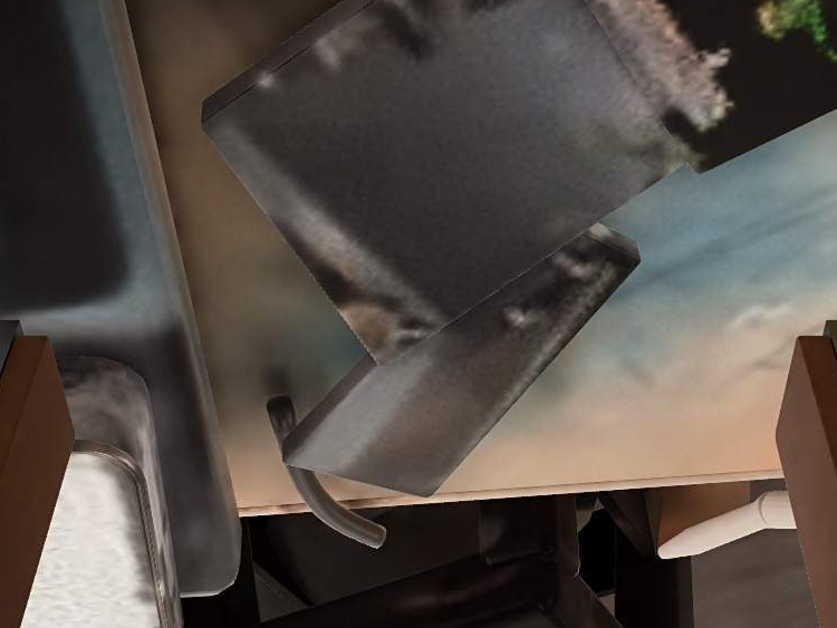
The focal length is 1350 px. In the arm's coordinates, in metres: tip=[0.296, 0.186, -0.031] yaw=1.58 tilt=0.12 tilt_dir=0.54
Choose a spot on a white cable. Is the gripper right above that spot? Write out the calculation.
White cable: at (776, 510)
Going straight down, the gripper lands at: (408, 134)
Error right in the picture ≈ 0.074 m
Error up in the picture ≈ -0.128 m
Picture right, in the arm's axes = (cos(yaw), sin(yaw)) = (cos(1.58), sin(1.58)) = (-0.009, 1.000)
Picture up, in the arm's axes = (-sin(yaw), cos(yaw)) = (-1.000, -0.009)
Move = error right · picture right + error up · picture up = 0.074 · (-0.009, 1.000) + (-0.128) · (-1.000, -0.009) = (0.127, 0.075) m
Target = tip + move = (0.296, 0.186) + (0.127, 0.075) = (0.423, 0.261) m
Distance to move = √(0.127² + 0.075²) = 0.147 m
Lined up (within 0.02 m)? 0.147 ≥ 0.02, so no
